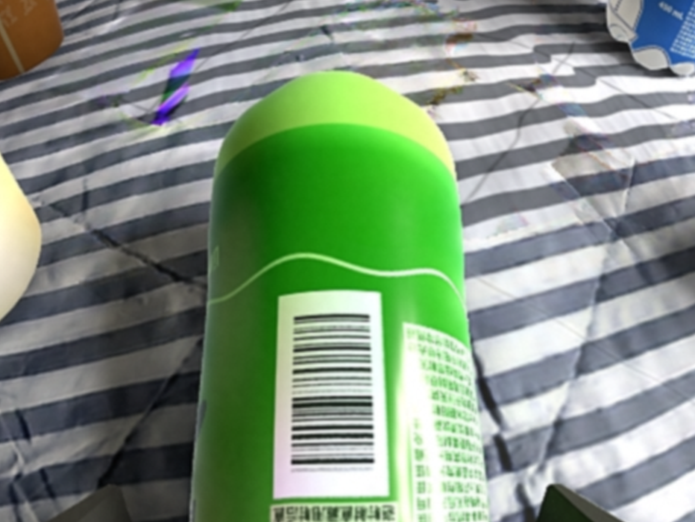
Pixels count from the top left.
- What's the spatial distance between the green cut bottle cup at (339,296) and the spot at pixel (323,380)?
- Approximately 16 mm.
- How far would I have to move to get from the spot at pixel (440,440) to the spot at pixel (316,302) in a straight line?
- Looks like 32 mm.
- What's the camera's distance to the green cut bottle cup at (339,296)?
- Roughly 94 mm from the viewpoint.
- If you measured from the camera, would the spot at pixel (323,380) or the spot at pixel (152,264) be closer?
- It's the spot at pixel (323,380).
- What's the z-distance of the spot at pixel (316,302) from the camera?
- Looks like 93 mm.
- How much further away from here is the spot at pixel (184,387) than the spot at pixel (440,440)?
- That's about 62 mm.
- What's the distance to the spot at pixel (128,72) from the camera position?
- About 231 mm from the camera.
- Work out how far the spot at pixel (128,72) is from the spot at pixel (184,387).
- That's roughly 165 mm.
